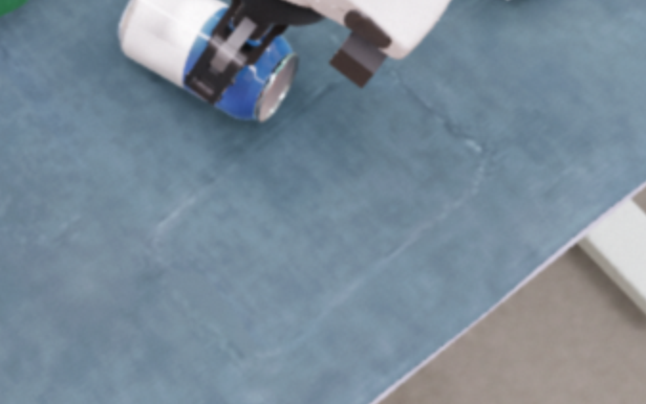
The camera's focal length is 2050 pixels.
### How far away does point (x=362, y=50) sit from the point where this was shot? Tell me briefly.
Maybe 1195 millimeters.

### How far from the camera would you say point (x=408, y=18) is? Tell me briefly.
1180 millimeters, roughly.

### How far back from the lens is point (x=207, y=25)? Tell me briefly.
1369 millimeters, roughly.

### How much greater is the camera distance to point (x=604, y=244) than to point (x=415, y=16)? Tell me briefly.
Roughly 1003 millimeters.

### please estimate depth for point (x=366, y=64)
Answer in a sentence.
It's 1194 millimeters away.

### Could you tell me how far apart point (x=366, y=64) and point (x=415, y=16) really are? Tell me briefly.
Approximately 40 millimeters.

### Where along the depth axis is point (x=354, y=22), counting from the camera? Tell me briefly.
1183 millimeters.

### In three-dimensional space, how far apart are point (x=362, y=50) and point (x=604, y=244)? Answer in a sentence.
I get 1036 millimeters.

